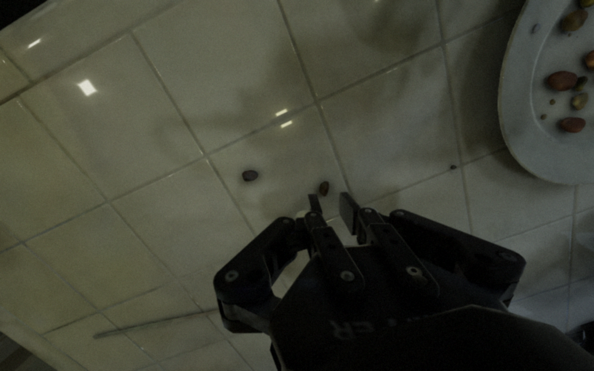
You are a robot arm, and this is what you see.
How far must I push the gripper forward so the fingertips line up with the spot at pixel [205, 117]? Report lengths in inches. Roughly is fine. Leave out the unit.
1
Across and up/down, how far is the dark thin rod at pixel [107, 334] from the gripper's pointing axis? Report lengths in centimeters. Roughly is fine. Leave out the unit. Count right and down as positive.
-27, 19
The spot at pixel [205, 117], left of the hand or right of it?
left
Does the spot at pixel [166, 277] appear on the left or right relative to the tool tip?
left
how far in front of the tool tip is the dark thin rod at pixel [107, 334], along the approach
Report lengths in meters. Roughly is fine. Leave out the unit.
0.02
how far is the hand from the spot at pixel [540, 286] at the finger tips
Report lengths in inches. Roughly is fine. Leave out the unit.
13
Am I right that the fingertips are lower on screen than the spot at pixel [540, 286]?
no
